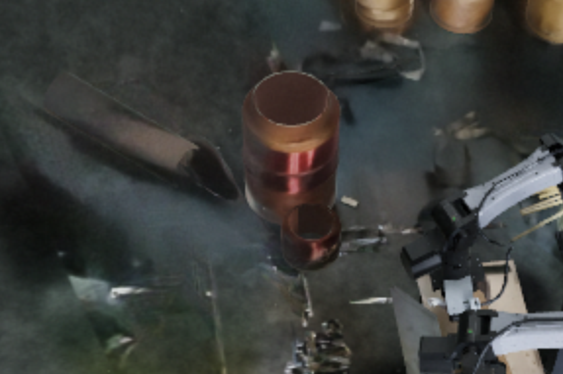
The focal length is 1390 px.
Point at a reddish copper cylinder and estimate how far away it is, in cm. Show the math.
Position in the image: (299, 167)
Edge pixels: (243, 147), (338, 147)
Size in pixels = 338 - 243 = 95 px
Actual size ≈ 22.9 cm
Distance from the camera = focal length * actual size / size in pixels = 1390 * 22.9 / 95 = 335.1 cm
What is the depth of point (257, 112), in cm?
327.1
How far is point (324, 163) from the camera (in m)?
3.369
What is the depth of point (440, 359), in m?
2.415
